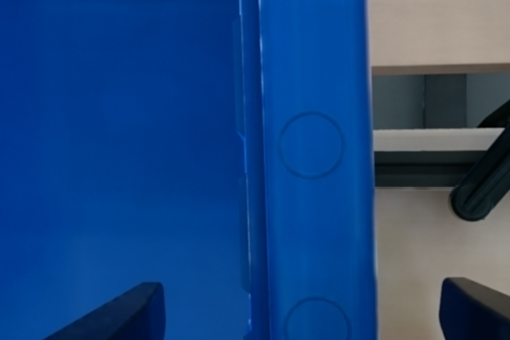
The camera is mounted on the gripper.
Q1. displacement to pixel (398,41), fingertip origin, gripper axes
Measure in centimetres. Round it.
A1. Right 7 centimeters; up 4 centimeters; forward 23 centimeters.

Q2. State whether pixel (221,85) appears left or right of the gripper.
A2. Left.

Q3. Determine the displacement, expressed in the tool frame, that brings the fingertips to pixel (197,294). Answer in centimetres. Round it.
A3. Left 4 centimeters; down 9 centimeters; forward 17 centimeters.

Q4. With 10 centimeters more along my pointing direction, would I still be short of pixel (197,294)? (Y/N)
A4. Y.

